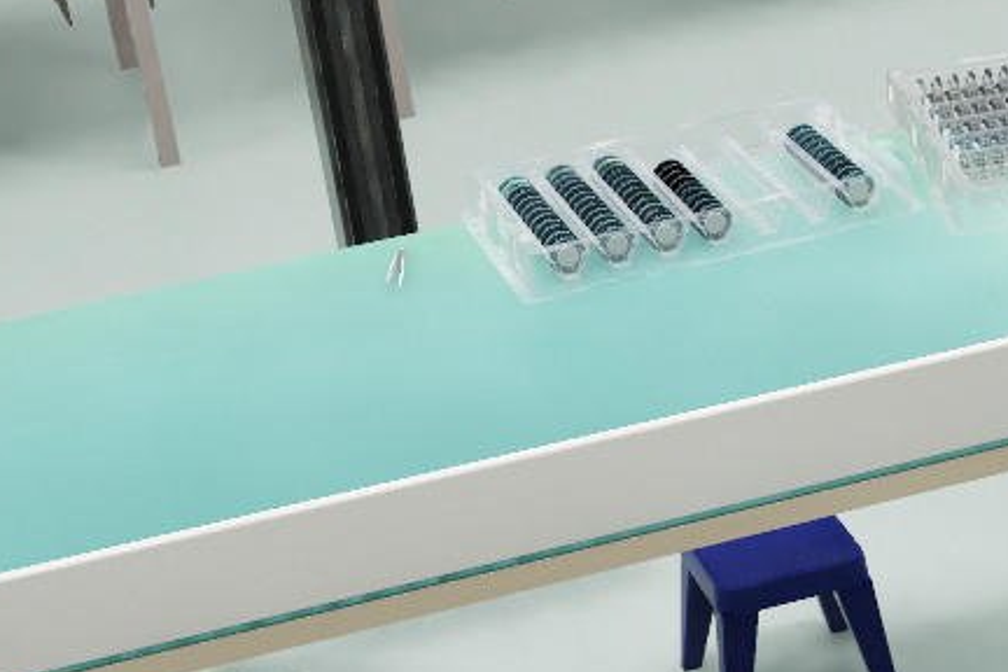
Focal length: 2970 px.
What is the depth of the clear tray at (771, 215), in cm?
319.0
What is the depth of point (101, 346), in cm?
305.9
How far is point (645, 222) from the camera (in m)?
3.125
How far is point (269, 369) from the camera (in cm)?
296.1
